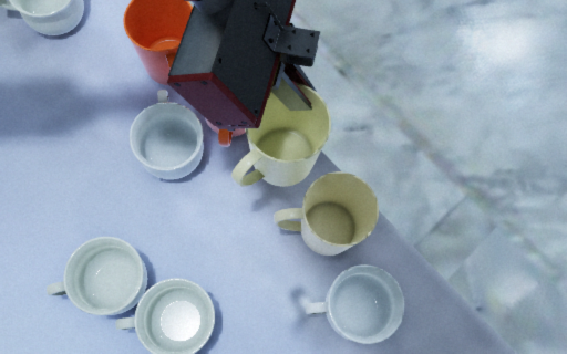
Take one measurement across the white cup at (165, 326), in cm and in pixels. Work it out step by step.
Actual span ≈ 8.4 cm
Opposite edges: (145, 347), (204, 290)
Span in the image = √((204 − 145)² + (347 − 290)²) = 82 px
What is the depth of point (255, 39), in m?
0.482
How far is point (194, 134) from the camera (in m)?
0.748
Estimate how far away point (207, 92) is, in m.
0.453
